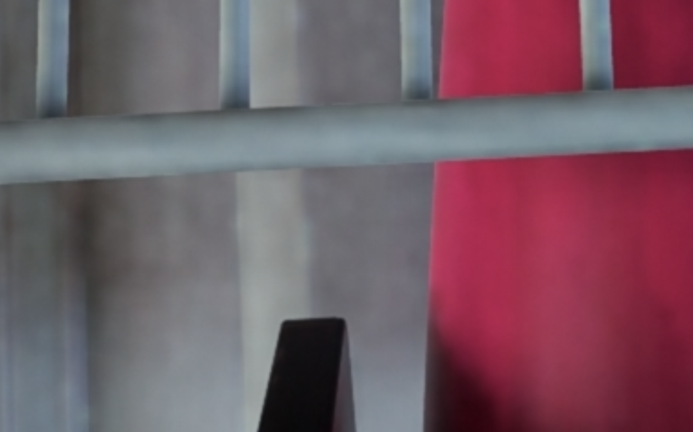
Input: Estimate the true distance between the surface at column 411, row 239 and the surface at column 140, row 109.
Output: Roughly 5.0 cm.
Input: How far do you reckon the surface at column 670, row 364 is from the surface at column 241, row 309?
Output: Roughly 11.4 cm.
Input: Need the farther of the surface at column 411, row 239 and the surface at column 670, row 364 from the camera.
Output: The surface at column 411, row 239.
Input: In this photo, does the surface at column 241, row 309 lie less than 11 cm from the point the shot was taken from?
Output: No.
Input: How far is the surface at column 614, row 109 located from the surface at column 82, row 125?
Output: Roughly 3.7 cm.
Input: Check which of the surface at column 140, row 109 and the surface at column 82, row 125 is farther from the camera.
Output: The surface at column 140, row 109.
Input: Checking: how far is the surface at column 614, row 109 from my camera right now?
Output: Roughly 9.7 cm.
